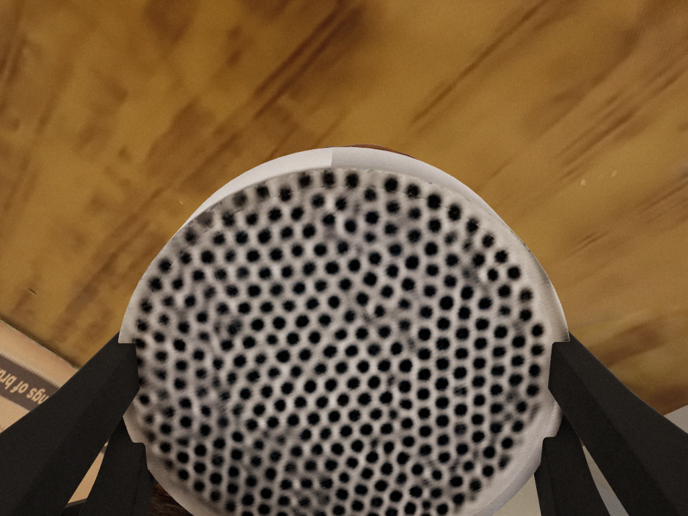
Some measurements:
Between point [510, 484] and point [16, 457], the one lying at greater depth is point [510, 484].
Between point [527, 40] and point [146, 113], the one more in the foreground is point [527, 40].
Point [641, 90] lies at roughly two hundred forty-five millimetres from the camera.
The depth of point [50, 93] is three hundred twenty-two millimetres.
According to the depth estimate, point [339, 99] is two hundred eighty-two millimetres from the camera.
